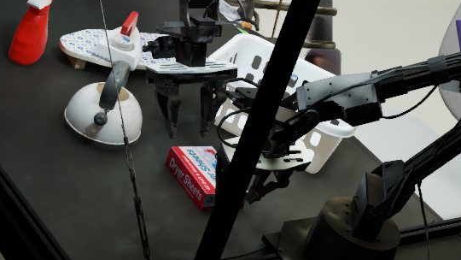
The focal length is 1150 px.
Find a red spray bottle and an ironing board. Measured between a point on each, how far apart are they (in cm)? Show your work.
Red spray bottle: at (25, 50), depth: about 190.8 cm
Ironing board: at (82, 39), depth: about 200.4 cm
Gap in the image plane: about 7.9 cm
Depth gap = 200.4 - 190.8 = 9.6 cm
Total distance = sqrt(gap in the image plane^2 + depth gap^2) = sqrt(7.9^2 + 9.6^2) = 12.4 cm
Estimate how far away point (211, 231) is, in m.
1.263
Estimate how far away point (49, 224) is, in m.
1.571
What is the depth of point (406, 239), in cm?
186.6
